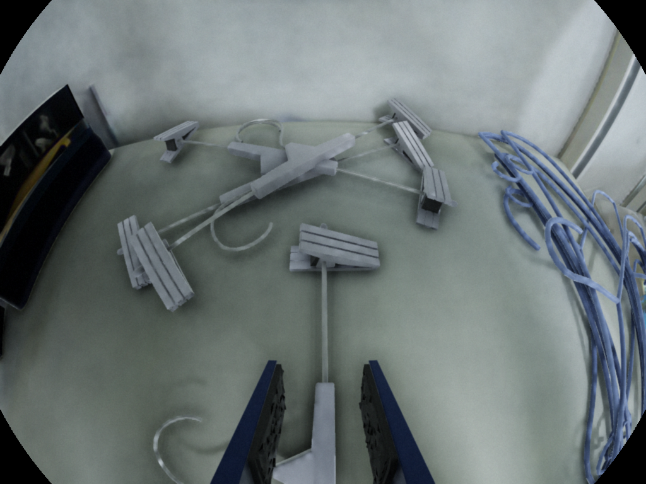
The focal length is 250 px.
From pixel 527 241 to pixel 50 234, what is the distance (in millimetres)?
495

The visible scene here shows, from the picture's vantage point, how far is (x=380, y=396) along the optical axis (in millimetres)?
72

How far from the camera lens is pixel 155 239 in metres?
0.127

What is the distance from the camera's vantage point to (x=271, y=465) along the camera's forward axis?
0.188 feet

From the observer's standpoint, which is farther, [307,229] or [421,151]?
[421,151]

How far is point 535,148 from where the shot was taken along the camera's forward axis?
0.221 metres

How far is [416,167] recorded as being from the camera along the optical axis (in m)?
0.211

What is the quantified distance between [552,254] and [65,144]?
481 millimetres

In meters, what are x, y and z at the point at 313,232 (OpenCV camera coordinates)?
(-0.005, -0.006, 0.146)

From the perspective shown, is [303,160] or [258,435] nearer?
[258,435]

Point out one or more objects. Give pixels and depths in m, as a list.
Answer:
- dark blue box [85, 153]: 0.200 m
- light grey clip assembly [301, 469]: 0.082 m
- blue tubing [583, 298]: 0.127 m

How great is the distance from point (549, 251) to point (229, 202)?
24.2 centimetres

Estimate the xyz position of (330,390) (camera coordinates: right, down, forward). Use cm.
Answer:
(0.3, 7.2, 10.6)

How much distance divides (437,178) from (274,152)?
132 mm

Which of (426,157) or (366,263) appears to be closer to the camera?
(366,263)

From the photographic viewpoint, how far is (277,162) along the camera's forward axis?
18.5 centimetres

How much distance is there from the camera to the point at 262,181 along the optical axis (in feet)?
0.534

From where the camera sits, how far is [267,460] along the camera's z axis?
55 mm
